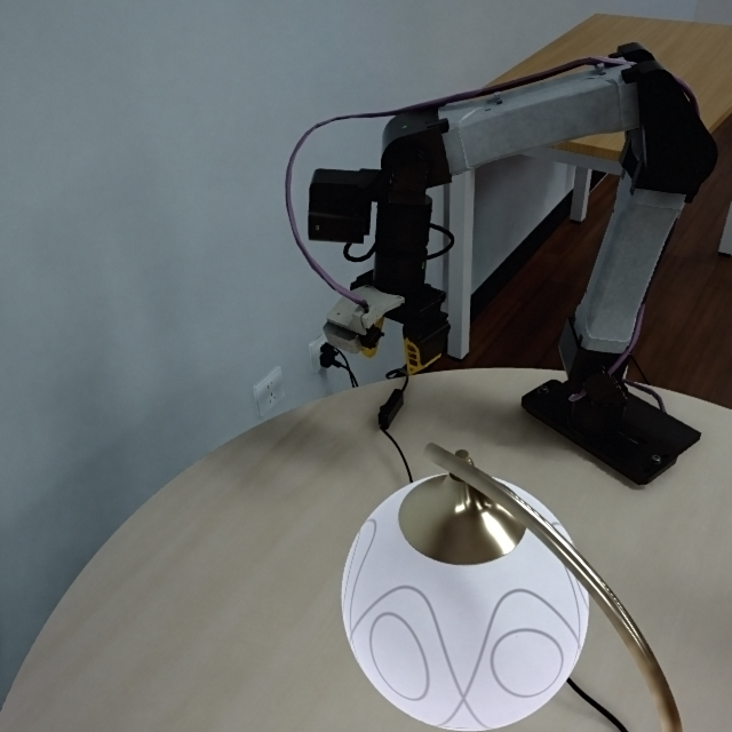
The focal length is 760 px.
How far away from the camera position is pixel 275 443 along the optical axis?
992 millimetres

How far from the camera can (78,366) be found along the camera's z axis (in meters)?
1.17

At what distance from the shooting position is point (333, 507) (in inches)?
35.31

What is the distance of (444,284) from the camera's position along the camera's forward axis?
7.461ft

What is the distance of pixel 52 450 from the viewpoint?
1.18 meters

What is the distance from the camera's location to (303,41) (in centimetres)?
139.6

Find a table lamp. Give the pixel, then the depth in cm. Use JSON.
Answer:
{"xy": [475, 641], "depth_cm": 36.4}

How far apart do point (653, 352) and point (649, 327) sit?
0.468 ft

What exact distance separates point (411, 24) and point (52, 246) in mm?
1019

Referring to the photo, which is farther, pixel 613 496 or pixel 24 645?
pixel 24 645

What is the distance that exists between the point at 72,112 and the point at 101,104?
0.05m

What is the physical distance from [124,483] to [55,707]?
648 mm

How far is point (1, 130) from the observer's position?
95.3 centimetres

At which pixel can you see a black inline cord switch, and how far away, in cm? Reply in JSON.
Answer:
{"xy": [394, 403], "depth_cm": 100.6}

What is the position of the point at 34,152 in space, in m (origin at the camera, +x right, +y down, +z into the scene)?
(-0.438, -0.282, 1.001)

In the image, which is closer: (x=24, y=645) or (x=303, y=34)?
(x=24, y=645)

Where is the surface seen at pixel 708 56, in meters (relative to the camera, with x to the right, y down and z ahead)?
(1.004, -0.907, 2.218)

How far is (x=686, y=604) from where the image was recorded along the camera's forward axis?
30.15 inches

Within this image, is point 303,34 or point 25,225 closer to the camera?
point 25,225
